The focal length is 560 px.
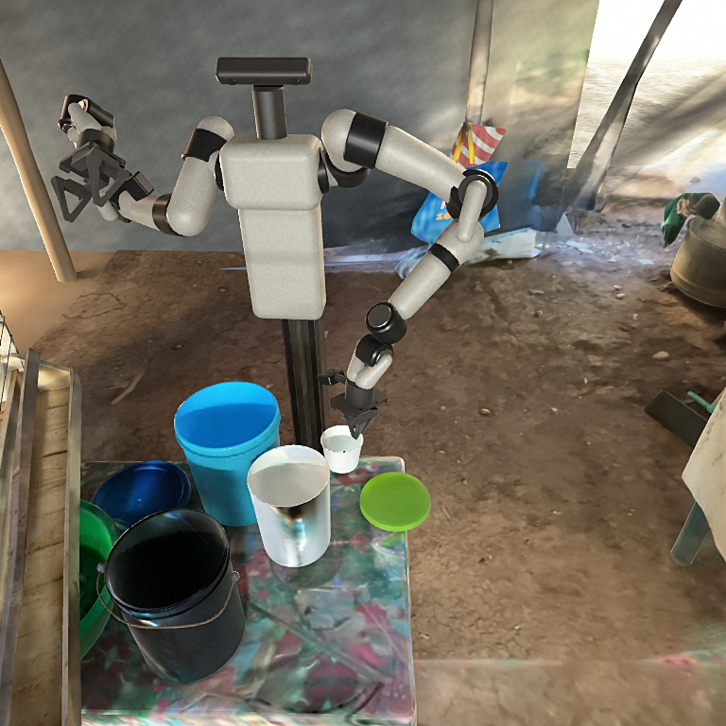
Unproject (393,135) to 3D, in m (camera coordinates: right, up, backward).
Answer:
(0.055, 0.407, -1.003)

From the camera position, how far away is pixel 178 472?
1.138m

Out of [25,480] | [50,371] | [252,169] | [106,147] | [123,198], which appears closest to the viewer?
[25,480]

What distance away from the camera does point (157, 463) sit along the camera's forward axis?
1.157 metres

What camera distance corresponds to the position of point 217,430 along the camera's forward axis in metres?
1.098

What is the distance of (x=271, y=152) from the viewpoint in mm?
1081

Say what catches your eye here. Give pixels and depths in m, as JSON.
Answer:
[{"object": "white plastic cup", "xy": [333, 442], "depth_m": 1.171}, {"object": "white tub", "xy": [301, 515], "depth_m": 0.882}, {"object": "lime green lid", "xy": [395, 492], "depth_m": 1.091}, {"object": "black bucket", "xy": [168, 607], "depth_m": 0.707}]

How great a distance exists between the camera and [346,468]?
112.7 centimetres

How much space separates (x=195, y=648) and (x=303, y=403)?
91.3cm

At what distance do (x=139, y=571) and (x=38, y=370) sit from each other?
50.4 centimetres

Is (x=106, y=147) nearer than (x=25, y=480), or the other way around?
(x=25, y=480)

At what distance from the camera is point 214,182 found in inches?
45.58

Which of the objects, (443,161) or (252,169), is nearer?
(443,161)

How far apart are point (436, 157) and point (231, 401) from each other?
0.591 m

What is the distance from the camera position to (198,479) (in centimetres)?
98.9

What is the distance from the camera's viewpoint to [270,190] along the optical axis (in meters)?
1.120

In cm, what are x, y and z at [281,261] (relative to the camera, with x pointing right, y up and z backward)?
(-18.2, 22.6, -124.5)

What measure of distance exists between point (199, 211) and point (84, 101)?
0.879ft
